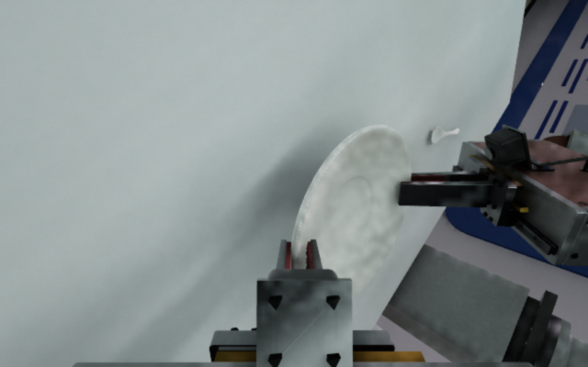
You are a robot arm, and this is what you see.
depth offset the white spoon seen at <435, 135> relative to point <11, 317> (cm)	27.2
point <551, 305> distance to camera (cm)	39.1
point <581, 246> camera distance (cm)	17.6
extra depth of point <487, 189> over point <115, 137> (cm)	10.1
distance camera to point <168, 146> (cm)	14.5
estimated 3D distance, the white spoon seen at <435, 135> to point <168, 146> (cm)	37.2
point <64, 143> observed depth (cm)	11.5
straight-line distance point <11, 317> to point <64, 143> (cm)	8.2
